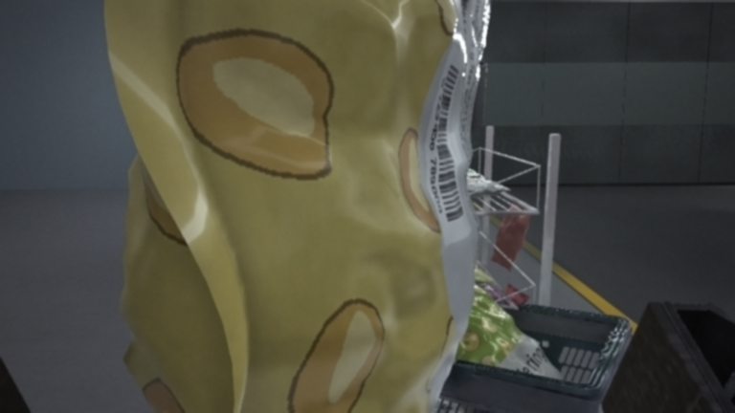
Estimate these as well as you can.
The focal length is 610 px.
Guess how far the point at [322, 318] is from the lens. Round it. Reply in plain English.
In this image, the depth of the point at [322, 318] is roughly 8 centimeters.
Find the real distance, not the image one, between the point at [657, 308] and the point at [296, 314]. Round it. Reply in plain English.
Taking depth into account, the point at [657, 308] and the point at [296, 314] are 5 centimeters apart.
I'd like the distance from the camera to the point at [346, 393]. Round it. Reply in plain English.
Relative to the camera, the point at [346, 393] sits at a depth of 9 centimeters.
